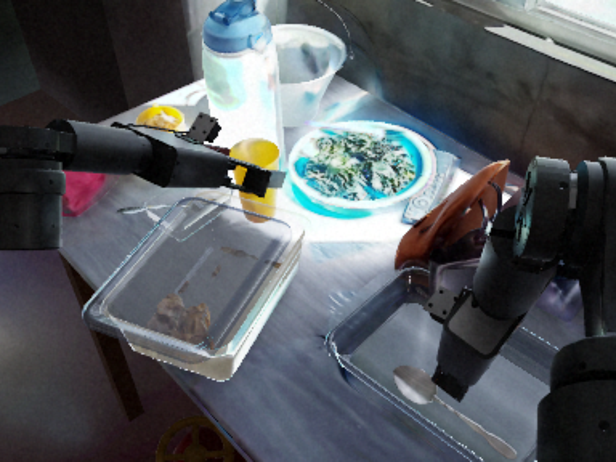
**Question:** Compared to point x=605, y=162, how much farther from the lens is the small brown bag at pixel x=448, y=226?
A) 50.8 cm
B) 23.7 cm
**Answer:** A

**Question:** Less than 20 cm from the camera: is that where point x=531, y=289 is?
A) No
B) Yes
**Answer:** A

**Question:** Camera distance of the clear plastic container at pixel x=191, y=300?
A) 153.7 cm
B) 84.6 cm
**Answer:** B

